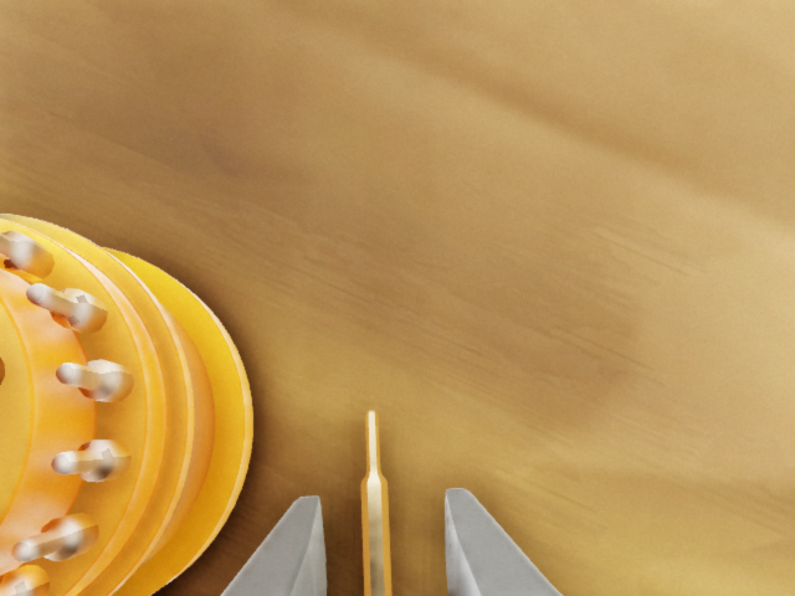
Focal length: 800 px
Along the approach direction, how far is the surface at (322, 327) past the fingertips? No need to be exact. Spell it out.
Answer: Three centimetres
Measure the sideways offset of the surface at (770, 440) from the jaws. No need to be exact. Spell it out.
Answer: Right six centimetres
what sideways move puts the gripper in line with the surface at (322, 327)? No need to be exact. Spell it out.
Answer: Left one centimetre
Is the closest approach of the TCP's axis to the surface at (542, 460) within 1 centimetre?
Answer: No
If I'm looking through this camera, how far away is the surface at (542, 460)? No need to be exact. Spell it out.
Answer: Thirteen centimetres
